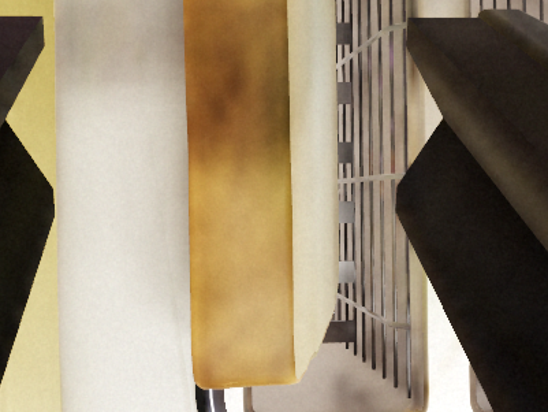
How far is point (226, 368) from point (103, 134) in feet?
0.166

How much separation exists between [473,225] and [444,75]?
0.013m

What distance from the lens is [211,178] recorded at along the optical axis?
0.142 metres

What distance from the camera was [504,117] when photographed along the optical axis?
0.074 metres

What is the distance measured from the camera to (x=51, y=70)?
1.120 ft

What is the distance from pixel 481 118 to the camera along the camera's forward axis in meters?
0.080

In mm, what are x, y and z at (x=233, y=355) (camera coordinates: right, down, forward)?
(-6, 20, 142)

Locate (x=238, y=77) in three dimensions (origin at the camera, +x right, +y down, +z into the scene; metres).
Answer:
(-0.005, -0.017, 0.141)

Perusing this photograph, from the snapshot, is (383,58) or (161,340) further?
(383,58)

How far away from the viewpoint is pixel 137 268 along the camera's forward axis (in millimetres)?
174

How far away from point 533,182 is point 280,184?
75 mm

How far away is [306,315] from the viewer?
16.0cm

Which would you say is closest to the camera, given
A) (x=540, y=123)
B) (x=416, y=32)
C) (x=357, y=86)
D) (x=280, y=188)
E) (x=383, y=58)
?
(x=540, y=123)

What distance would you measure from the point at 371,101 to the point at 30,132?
14.9 cm

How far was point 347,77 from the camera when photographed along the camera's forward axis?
0.264 metres

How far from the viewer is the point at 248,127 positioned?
0.141m

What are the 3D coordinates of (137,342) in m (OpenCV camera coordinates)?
(-0.023, 0.023, 0.174)

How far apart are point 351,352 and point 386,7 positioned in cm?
8.9

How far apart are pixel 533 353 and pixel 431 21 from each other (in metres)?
0.043

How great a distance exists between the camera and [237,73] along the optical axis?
0.141 m

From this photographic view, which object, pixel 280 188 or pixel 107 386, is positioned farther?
pixel 107 386

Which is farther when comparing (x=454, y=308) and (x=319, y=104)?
(x=319, y=104)

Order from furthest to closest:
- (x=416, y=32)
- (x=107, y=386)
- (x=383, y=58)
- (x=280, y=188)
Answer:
(x=383, y=58) > (x=107, y=386) > (x=280, y=188) > (x=416, y=32)
